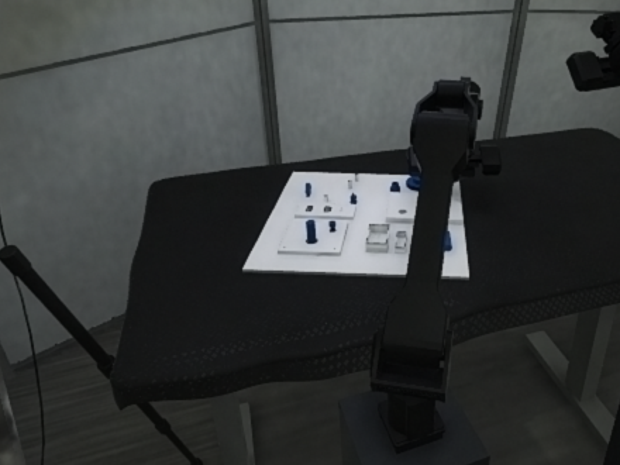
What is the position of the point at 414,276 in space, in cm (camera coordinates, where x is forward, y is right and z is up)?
(62.6, 12.5, -5.0)

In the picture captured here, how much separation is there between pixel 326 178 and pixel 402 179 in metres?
0.172

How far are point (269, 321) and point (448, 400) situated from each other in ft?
0.968

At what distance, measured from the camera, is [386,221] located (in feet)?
3.459

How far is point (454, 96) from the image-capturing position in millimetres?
712

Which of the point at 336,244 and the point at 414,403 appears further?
the point at 336,244

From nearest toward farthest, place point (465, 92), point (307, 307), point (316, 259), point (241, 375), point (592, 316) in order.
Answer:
point (465, 92)
point (241, 375)
point (307, 307)
point (316, 259)
point (592, 316)

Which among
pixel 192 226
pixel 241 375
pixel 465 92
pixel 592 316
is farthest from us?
pixel 592 316

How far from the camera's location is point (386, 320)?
2.010 feet

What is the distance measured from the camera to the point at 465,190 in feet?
3.795

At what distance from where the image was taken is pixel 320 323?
33.08 inches

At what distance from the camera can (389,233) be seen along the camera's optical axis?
1.017 meters

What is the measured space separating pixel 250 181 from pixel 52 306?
1.516 ft

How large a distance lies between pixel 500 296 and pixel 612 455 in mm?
414

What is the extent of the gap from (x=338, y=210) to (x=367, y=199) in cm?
8.3

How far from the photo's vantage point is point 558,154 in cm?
128.6

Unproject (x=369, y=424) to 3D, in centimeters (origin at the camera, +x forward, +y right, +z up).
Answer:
(67.8, 7.8, -23.0)

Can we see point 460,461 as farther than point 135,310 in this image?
No

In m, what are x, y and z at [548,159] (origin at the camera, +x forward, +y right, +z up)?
(1.262, 0.596, 0.181)

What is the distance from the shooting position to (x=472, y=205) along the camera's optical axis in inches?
43.38

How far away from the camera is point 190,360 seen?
810 millimetres

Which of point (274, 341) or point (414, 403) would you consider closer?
point (414, 403)

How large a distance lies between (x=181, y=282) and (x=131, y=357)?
16.7 centimetres
